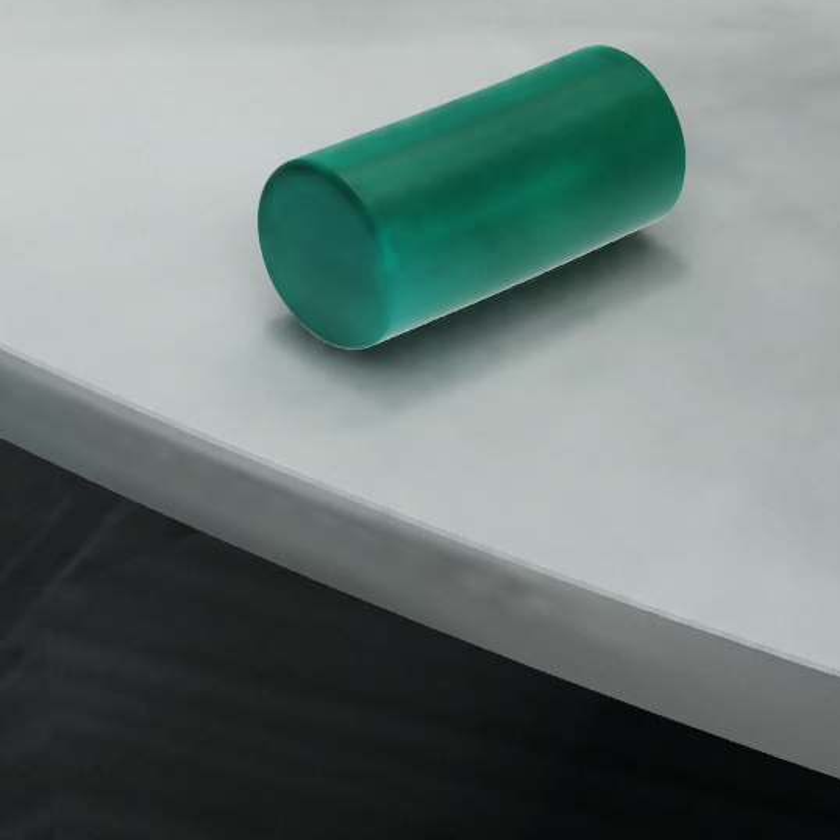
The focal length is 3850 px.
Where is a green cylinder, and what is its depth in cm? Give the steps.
Pixel: (553, 156)
Opposite edges: (270, 277), (677, 114)
Span in pixels = √((677 − 270)² + (277 − 114)²) = 438 px
True span ≈ 6.8 cm
Depth = focal length × true span / span in pixels = 3850 × 6.8 / 438 = 59.8 cm
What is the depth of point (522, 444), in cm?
54.8
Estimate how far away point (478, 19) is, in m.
0.672
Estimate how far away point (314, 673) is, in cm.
171.6
